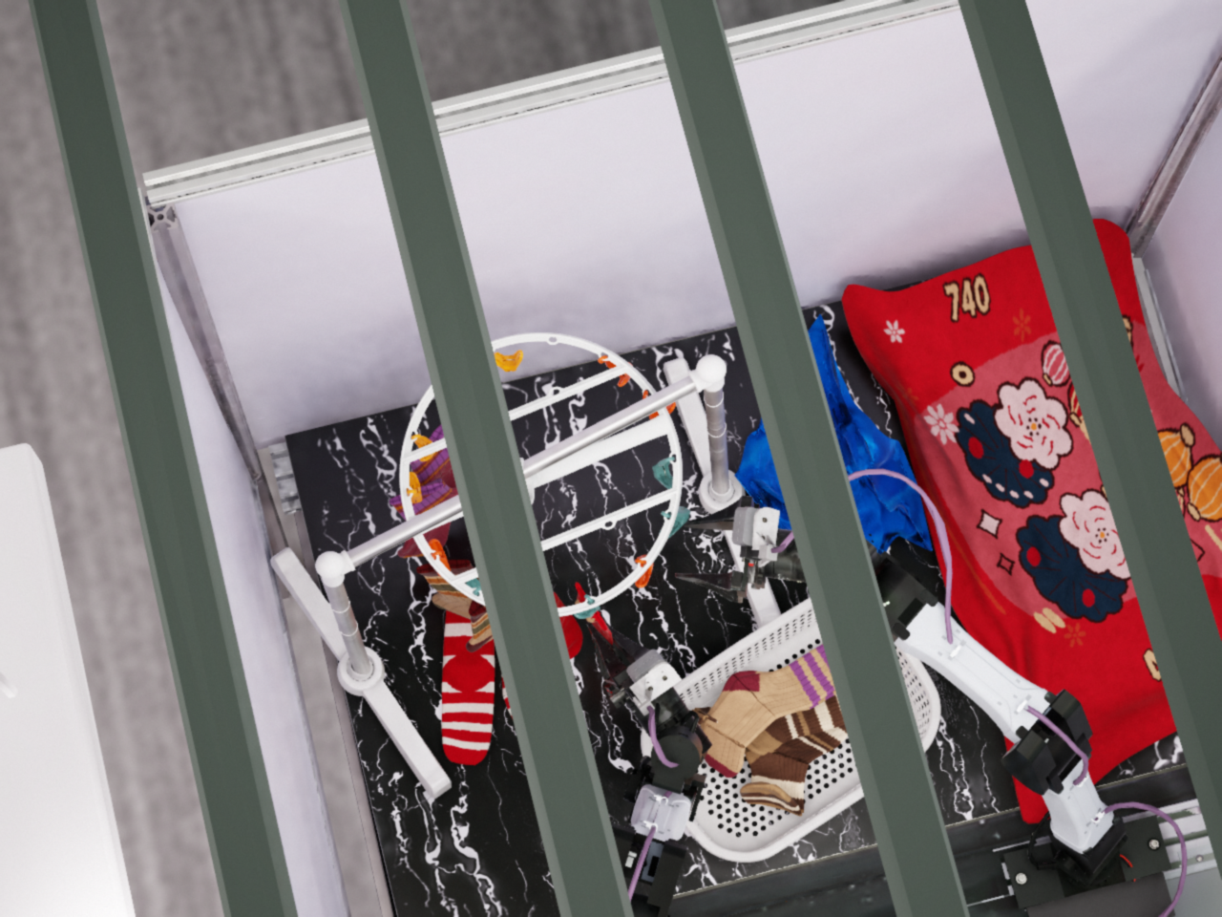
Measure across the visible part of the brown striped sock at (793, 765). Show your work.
Real size: about 8.3 cm
Edges: (788, 741), (803, 805)
Size in the image = sqrt((803 - 788)^2 + (805 - 741)^2) = 66 px
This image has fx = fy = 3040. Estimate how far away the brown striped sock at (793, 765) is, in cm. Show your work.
Depth = focal length * real size / size in the image = 3040 * 8.3 / 66 = 382.3 cm
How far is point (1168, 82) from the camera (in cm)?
356.3
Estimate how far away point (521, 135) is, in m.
3.18
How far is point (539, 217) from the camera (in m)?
3.44
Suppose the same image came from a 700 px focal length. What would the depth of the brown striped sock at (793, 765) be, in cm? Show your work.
Depth = focal length * real size / size in the image = 700 * 8.3 / 66 = 88.0 cm
